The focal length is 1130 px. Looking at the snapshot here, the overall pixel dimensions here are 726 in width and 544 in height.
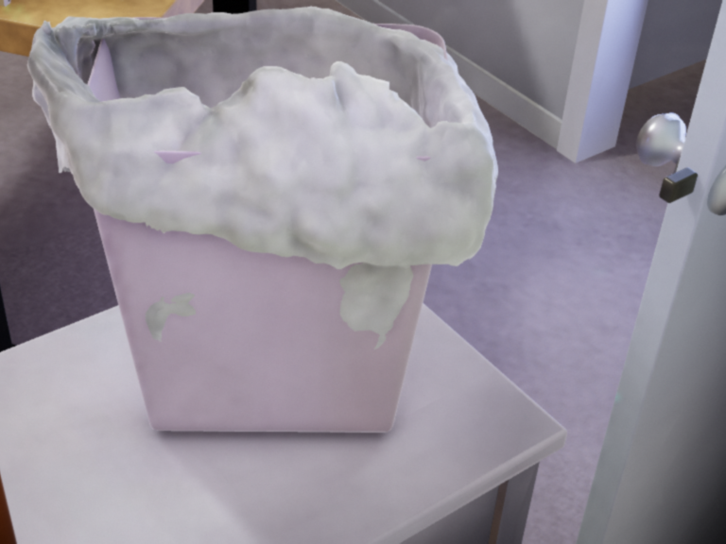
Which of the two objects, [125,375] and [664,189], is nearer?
[125,375]

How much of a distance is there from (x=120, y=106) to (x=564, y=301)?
1502mm

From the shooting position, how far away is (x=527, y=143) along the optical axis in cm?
246.4

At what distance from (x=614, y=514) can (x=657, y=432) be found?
0.395ft

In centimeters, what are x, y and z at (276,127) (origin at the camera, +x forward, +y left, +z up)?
(64.7, 5.0, 8.3)

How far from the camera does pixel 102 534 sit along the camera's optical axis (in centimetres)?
77.5

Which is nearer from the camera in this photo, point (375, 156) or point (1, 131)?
point (375, 156)

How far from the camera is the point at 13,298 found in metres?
1.99

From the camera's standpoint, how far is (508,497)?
0.89 metres

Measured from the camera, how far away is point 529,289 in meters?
2.08

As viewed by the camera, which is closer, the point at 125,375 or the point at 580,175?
the point at 125,375

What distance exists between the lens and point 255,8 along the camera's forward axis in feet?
8.12

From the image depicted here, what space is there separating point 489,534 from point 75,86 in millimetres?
496

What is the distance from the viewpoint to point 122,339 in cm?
92.4

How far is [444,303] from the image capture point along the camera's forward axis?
6.684 feet

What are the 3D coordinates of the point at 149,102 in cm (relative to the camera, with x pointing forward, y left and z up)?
(65.4, 12.3, 9.8)

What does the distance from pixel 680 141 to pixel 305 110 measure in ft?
1.69
